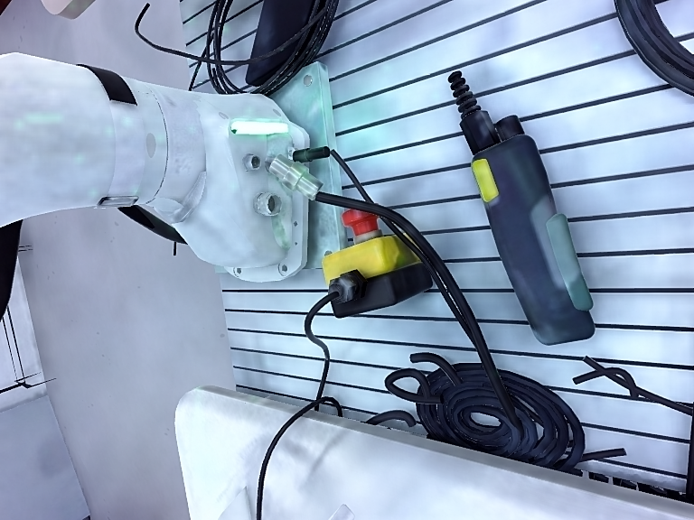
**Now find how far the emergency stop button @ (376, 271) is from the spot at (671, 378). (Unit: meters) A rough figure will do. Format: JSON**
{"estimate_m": 0.24}

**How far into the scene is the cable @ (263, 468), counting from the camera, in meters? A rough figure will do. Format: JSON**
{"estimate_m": 0.42}

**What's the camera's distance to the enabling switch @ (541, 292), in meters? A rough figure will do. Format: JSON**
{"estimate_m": 0.31}

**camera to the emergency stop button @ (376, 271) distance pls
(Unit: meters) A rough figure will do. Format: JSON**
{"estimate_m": 0.34}

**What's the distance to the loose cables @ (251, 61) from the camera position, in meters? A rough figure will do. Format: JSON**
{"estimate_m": 0.41}

